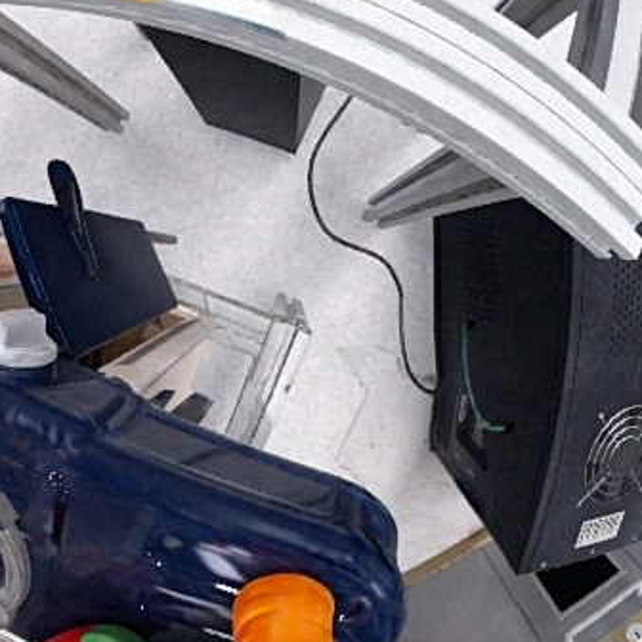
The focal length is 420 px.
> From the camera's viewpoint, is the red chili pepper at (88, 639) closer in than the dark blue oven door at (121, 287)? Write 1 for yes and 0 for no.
1
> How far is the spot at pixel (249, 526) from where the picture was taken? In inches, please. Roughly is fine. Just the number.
4
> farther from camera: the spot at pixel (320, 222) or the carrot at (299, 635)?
spot at pixel (320, 222)
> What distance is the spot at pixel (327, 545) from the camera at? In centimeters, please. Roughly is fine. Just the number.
11
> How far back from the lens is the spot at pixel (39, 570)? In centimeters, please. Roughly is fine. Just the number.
10
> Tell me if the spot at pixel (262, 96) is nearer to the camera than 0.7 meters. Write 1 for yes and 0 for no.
1
